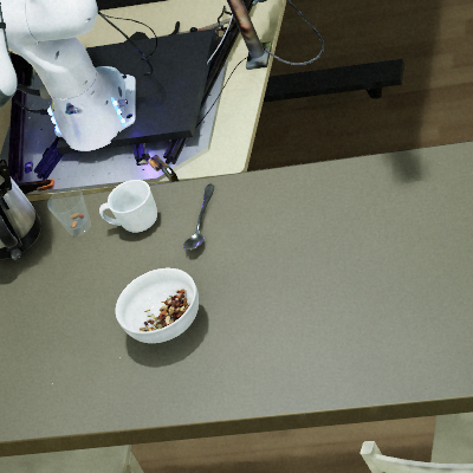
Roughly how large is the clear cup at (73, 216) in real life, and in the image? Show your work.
Real size ~ 10.1 cm
Endpoints: (59, 189), (82, 233)
Size in the image = sqrt((82 - 59)**2 + (233 - 189)**2) = 50 px
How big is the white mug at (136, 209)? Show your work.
Real size ~ 10.5 cm
Endpoints: (112, 191), (153, 222)
Size in the image = sqrt((153 - 112)**2 + (222 - 191)**2) = 51 px
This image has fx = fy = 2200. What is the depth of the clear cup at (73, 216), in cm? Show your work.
Depth = focal length * real size / size in the image = 2200 * 10.1 / 50 = 444.4 cm
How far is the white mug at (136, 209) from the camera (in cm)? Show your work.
Depth = focal length * real size / size in the image = 2200 * 10.5 / 51 = 452.9 cm
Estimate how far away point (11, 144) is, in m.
4.802
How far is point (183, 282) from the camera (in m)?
4.219
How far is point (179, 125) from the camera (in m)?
4.631
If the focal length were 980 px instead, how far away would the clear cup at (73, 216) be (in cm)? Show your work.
Depth = focal length * real size / size in the image = 980 * 10.1 / 50 = 198.0 cm
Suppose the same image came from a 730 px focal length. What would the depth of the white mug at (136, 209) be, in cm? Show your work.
Depth = focal length * real size / size in the image = 730 * 10.5 / 51 = 150.3 cm
